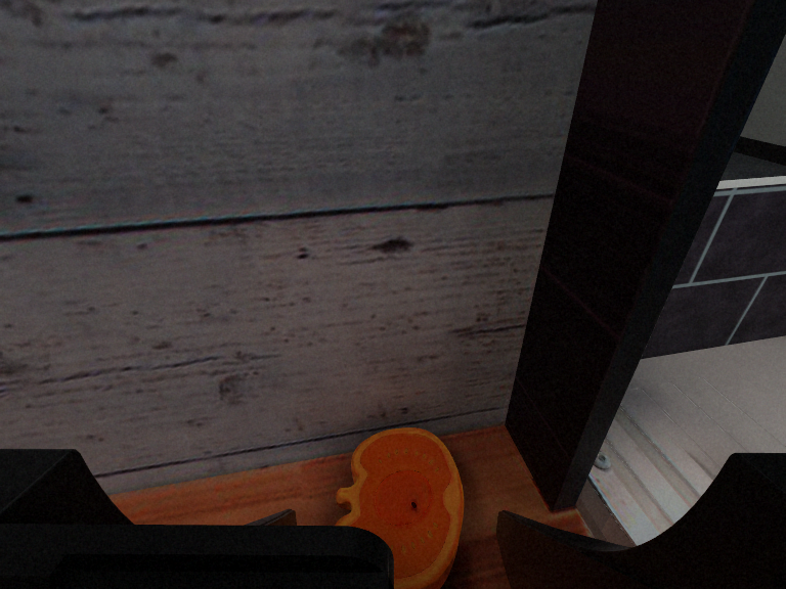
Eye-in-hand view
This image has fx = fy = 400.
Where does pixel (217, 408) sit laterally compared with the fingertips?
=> left by 7.1 centimetres
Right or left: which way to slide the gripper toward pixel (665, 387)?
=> right
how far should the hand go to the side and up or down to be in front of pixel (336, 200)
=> left by 1.9 centimetres, up by 11.2 centimetres
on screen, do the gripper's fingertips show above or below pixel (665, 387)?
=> below
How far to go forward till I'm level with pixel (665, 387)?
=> roughly 6.3 centimetres
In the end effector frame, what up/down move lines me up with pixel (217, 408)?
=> up by 3.0 centimetres
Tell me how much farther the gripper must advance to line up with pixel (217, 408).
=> roughly 2.5 centimetres
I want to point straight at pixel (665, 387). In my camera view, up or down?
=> up
